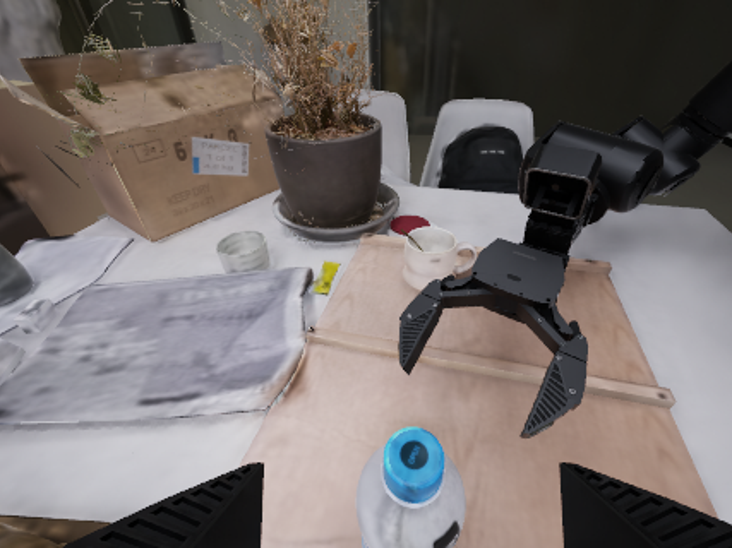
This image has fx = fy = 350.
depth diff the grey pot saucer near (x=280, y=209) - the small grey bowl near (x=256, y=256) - 15 centimetres
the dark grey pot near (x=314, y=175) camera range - 64 centimetres
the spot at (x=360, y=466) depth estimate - 36 centimetres
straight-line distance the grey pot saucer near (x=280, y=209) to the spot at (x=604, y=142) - 60 centimetres
